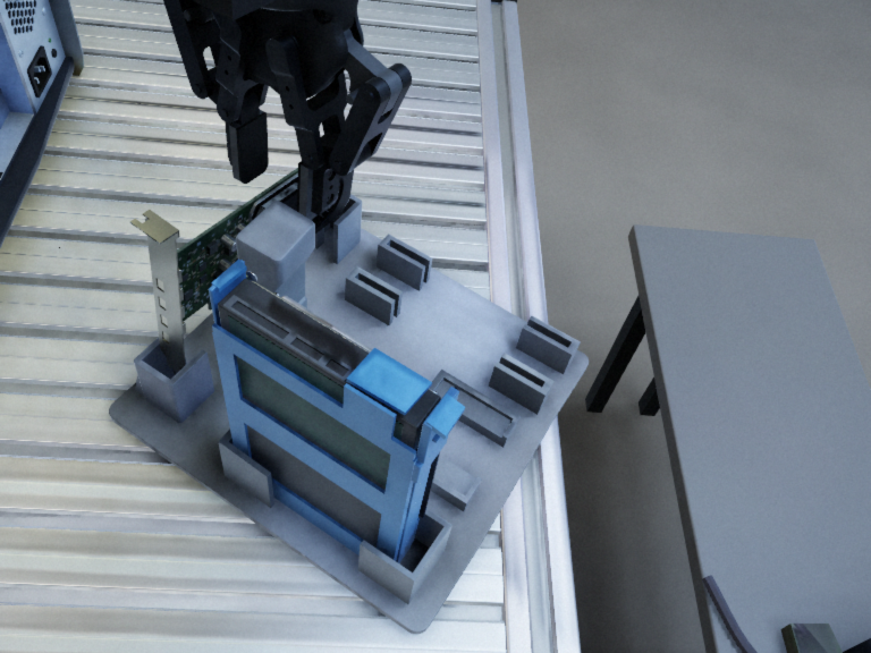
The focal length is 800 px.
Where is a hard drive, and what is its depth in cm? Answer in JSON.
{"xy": [363, 440], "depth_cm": 33.0}
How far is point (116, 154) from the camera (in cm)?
59.1
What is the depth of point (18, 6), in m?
0.540
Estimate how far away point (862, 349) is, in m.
1.426
